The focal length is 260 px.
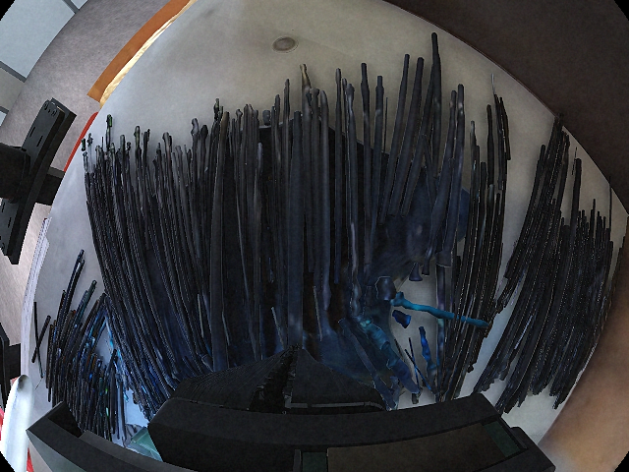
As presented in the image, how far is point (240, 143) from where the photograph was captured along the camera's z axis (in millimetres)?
168

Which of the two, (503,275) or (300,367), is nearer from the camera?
(300,367)

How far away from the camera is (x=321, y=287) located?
145 mm

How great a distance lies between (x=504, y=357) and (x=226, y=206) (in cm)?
23.7

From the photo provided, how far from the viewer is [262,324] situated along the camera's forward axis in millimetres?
154

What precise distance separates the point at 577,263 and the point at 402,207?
18.9 cm

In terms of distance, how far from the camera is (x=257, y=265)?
14.4 cm

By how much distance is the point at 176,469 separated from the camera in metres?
0.028

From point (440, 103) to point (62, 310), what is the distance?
14.75 inches

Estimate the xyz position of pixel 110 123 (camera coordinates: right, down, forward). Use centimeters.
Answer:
(-18.8, -10.4, 17.5)

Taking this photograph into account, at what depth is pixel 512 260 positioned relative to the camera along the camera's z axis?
0.161 meters

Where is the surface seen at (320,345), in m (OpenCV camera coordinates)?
(0.004, 0.063, 0.143)

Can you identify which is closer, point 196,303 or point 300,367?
point 300,367

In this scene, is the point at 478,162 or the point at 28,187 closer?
the point at 478,162

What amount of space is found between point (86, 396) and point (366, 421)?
27.0 centimetres

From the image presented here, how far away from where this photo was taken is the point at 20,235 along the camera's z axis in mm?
176

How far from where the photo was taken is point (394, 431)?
3.6 cm
